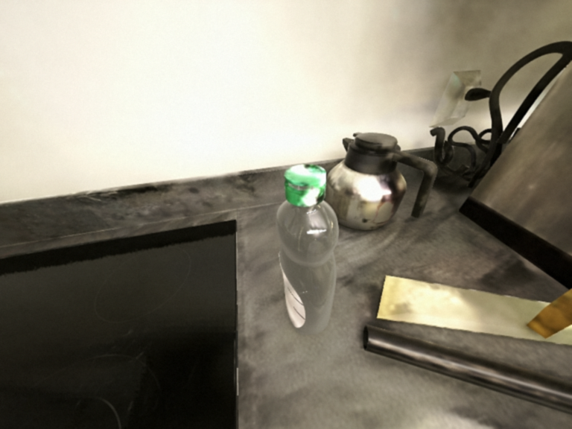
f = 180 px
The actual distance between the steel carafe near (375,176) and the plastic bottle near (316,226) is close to 27.4cm.
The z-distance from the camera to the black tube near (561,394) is 17.9cm.
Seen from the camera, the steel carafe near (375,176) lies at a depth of 34.5cm.
